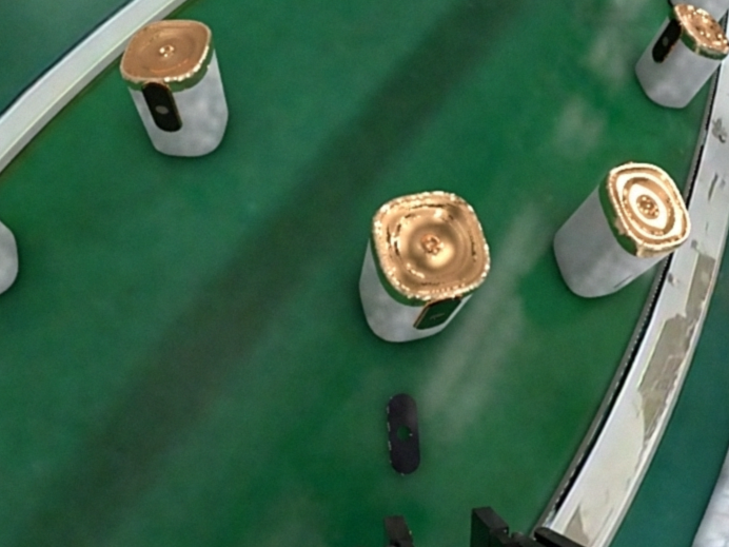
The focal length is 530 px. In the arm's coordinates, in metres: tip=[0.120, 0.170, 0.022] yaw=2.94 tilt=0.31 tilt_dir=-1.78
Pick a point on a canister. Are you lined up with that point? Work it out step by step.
Canister: at (438, 256)
Where the gripper would land: (403, 518)
Error right in the picture: about 0.011 m
Error up in the picture: about 0.113 m
Picture right, in the arm's axes = (cos(yaw), sin(yaw)) = (cos(2.94), sin(2.94)) = (-0.980, 0.200)
Picture up, in the arm's axes = (-sin(yaw), cos(yaw)) = (-0.200, -0.980)
Move = error right * picture right + error up * picture up = 0.011 * (-0.980, 0.200) + 0.113 * (-0.200, -0.980) = (-0.033, -0.109) m
Goal = tip + move = (0.120, 0.170) + (-0.033, -0.109) = (0.087, 0.061) m
Length of the move = sqrt((-0.033)^2 + (-0.109)^2) = 0.114 m
Lined up (within 0.02 m)? 0.114 >= 0.02, so no
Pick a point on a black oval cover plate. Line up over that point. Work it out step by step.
Black oval cover plate: at (398, 416)
Where the gripper would land: (403, 518)
Error right in the picture: about -0.001 m
Error up in the picture: about 0.053 m
Picture right, in the arm's axes = (cos(yaw), sin(yaw)) = (cos(2.94), sin(2.94)) = (-0.980, 0.200)
Picture up, in the arm's axes = (-sin(yaw), cos(yaw)) = (-0.200, -0.980)
Move = error right * picture right + error up * picture up = -0.001 * (-0.980, 0.200) + 0.053 * (-0.200, -0.980) = (-0.010, -0.052) m
Goal = tip + move = (0.120, 0.170) + (-0.010, -0.052) = (0.110, 0.118) m
Length of the move = sqrt((-0.010)^2 + (-0.052)^2) = 0.053 m
Lined up already (within 0.02 m)? 0.053 >= 0.02, so no
